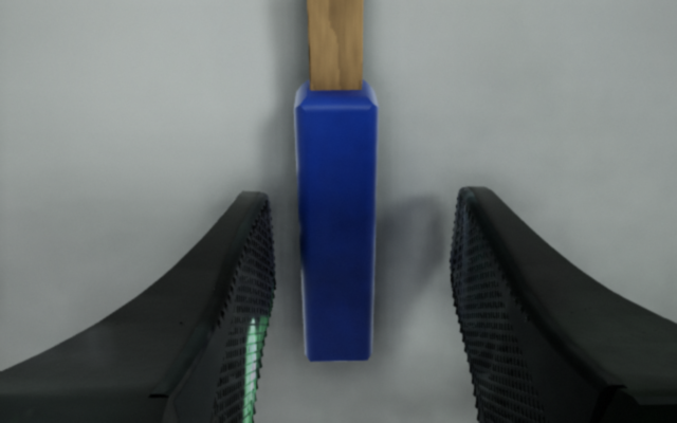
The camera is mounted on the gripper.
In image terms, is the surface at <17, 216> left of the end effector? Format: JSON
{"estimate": true}

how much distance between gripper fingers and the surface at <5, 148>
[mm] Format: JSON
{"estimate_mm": 81}

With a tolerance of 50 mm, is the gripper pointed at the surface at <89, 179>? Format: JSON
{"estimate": false}

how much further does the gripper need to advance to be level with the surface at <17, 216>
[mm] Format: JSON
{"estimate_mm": 10}

